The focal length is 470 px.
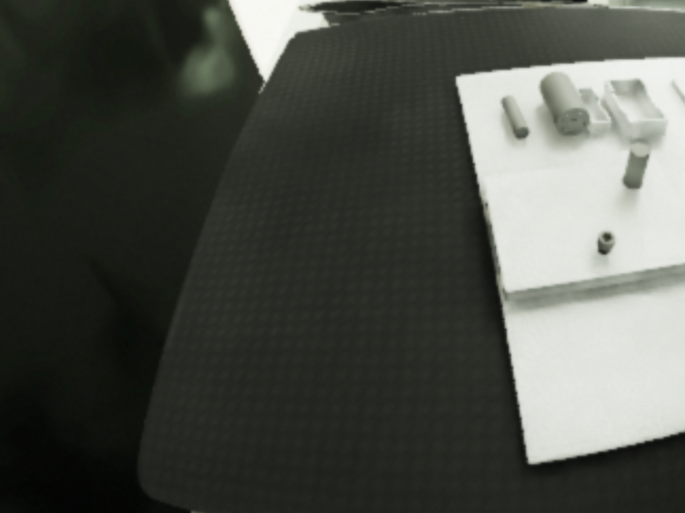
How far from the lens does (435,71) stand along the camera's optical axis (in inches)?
19.30

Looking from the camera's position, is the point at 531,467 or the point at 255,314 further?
the point at 255,314

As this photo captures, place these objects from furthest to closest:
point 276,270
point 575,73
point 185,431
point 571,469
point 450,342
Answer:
point 575,73, point 276,270, point 185,431, point 450,342, point 571,469

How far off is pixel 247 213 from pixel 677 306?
370mm

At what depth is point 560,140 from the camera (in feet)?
1.23

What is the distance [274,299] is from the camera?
1.229ft

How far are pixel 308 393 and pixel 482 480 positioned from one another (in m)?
0.13

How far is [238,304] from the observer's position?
1.257 feet

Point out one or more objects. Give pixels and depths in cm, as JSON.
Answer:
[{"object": "gray thick cylinder", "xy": [552, 87], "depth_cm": 37.5}]

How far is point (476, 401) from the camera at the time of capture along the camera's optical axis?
283mm

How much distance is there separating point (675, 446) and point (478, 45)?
0.47 m

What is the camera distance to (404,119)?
45.4 cm

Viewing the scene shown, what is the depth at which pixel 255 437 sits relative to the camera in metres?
0.31

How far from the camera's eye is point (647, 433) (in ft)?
0.75

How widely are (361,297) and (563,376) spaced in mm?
156

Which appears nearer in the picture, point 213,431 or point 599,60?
point 213,431

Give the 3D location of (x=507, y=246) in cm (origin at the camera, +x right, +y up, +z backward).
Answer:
(11.5, 0.7, -31.6)

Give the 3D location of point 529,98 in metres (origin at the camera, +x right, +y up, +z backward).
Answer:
(0.177, 0.156, -0.417)
